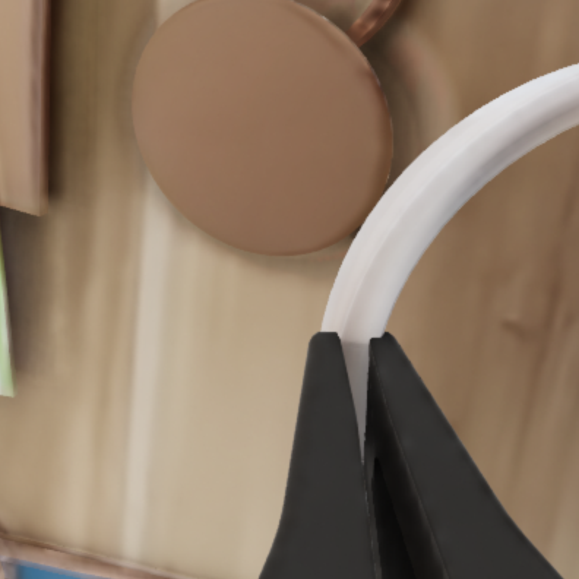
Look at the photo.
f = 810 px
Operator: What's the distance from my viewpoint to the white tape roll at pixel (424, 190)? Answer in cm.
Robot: around 9.6 cm
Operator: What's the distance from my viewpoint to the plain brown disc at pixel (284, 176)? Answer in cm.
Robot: around 22.1 cm
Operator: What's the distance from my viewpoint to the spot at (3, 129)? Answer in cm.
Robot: around 22.7 cm
